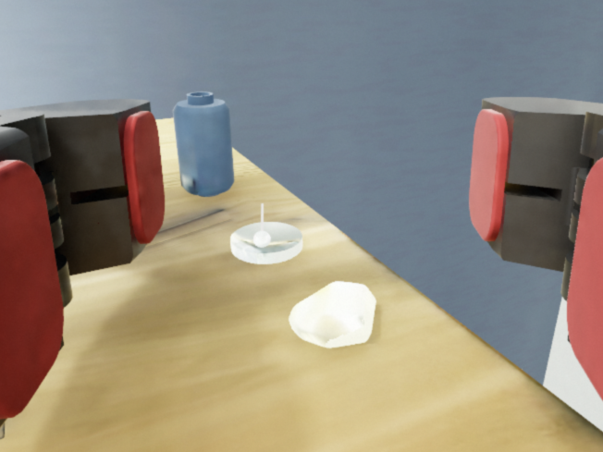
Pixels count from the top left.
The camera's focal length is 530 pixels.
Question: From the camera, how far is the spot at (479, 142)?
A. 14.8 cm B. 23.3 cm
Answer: A

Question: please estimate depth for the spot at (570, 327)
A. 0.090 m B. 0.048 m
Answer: A

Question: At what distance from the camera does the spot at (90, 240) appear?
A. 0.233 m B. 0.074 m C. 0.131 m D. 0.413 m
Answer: C

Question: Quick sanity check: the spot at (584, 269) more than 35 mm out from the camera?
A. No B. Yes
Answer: B

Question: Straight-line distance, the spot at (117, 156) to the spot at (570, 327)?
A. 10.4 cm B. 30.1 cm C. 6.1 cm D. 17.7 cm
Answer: A

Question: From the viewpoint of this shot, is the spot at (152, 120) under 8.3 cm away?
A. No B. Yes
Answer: A

